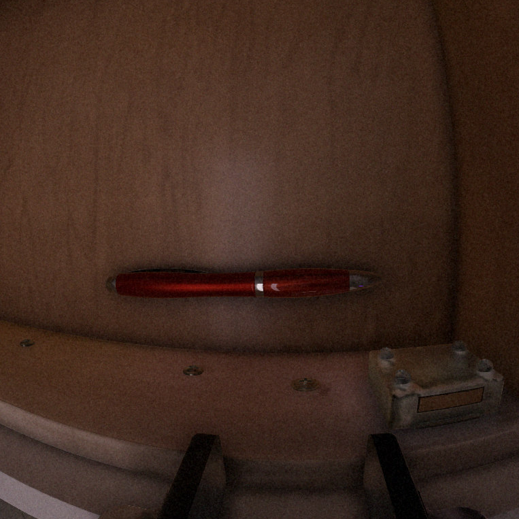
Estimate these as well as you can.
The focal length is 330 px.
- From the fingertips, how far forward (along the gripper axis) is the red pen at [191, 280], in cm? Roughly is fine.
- Around 7 cm
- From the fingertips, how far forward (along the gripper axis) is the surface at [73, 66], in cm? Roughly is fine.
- Around 10 cm
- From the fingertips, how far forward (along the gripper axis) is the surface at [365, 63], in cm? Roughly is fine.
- Around 9 cm
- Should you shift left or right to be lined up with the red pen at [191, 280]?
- Left
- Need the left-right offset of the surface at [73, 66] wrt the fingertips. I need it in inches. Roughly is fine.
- Left 6 in
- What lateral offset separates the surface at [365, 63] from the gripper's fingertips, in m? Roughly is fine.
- Right 0.04 m
